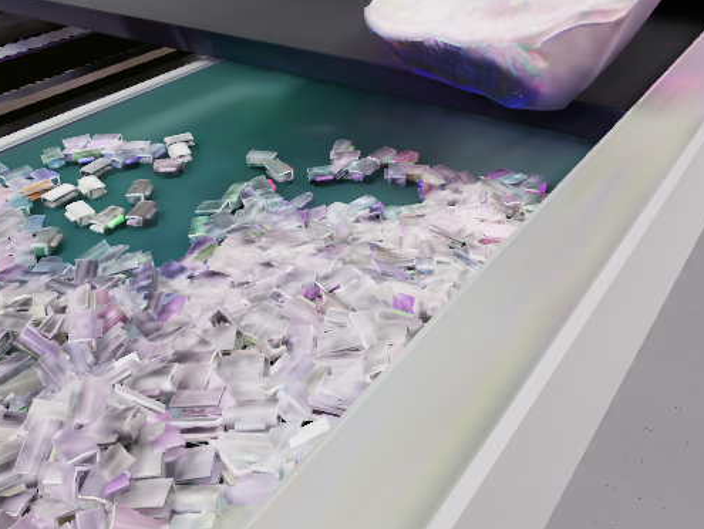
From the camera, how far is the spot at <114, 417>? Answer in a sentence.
In camera coordinates, the spot at <114, 417> has a depth of 119 mm.
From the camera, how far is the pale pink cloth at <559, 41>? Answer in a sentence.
In camera coordinates, the pale pink cloth at <559, 41> has a depth of 177 mm.
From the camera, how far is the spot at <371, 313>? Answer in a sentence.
In camera coordinates, the spot at <371, 313> has a depth of 147 mm.
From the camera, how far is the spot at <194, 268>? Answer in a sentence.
In camera coordinates, the spot at <194, 268> has a depth of 178 mm.
